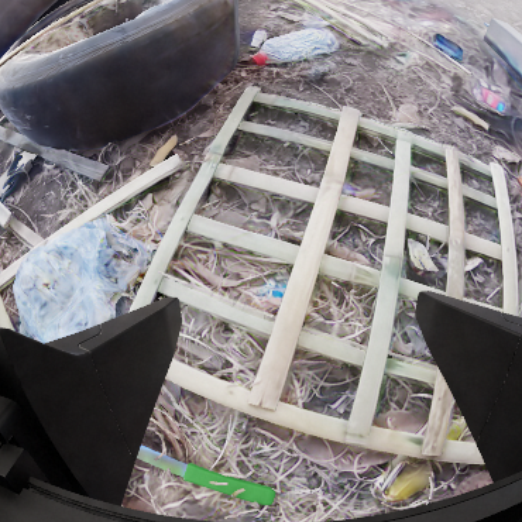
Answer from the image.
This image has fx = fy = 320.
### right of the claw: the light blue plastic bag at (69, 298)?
no

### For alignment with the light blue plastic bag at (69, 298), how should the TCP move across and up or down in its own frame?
30.8 centimetres left, then 12.6 centimetres down

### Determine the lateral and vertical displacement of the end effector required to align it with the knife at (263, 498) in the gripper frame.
2.6 centimetres left, then 29.1 centimetres down

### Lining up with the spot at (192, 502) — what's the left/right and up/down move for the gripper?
10.7 centimetres left, then 30.5 centimetres down

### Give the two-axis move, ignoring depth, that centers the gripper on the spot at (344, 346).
6.9 centimetres right, then 15.3 centimetres down

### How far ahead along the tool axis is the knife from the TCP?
around 8.9 centimetres

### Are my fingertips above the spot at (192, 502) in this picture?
yes

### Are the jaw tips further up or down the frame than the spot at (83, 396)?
up

